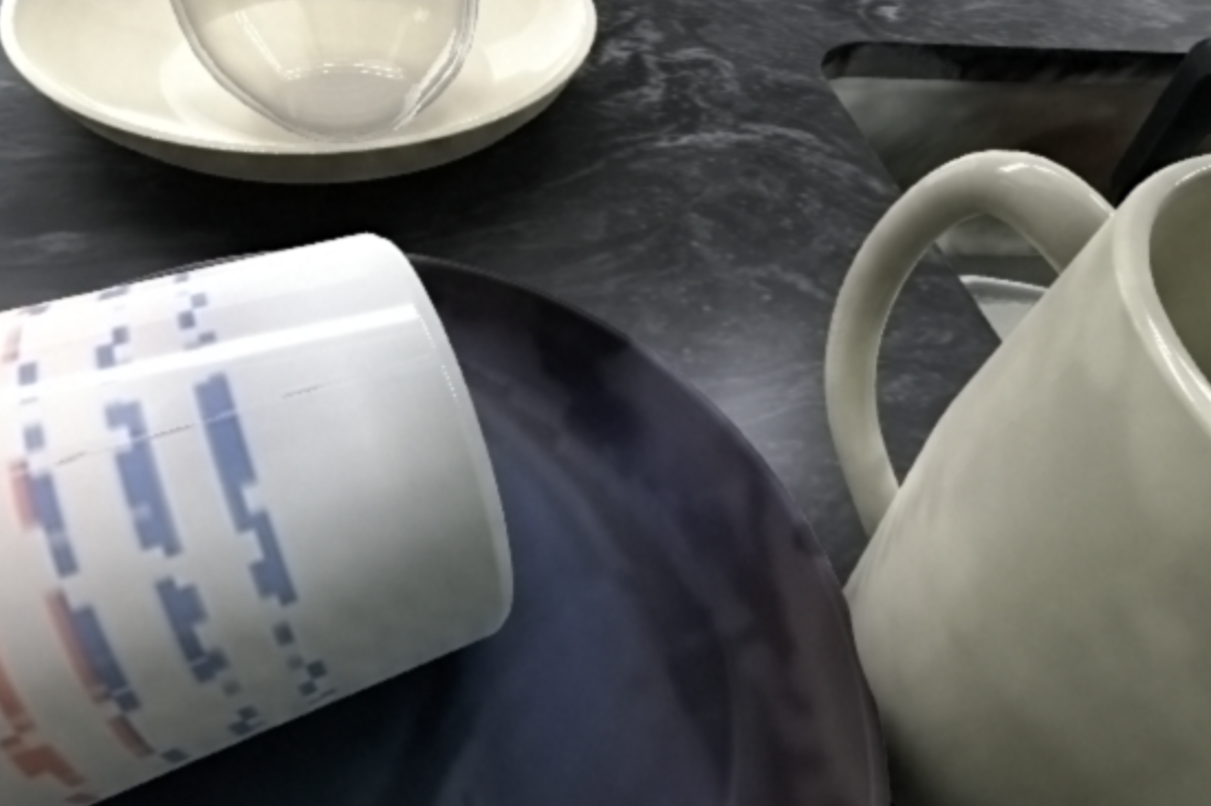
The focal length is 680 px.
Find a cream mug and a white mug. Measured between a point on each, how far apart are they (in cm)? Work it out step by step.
Cream mug: at (1102, 586), depth ≈ 7.9 cm
White mug: at (285, 445), depth ≈ 9.3 cm
Offset in the image plane ≈ 10.0 cm
Depth offset = 9.3 - 7.9 = 1.4 cm
Total distance = √(offset in the image plane² + depth offset²) = √(10.0² + 1.4²) = 10.1 cm
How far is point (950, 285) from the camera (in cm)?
25.2
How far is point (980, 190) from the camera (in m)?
0.111
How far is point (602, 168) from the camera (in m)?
0.279
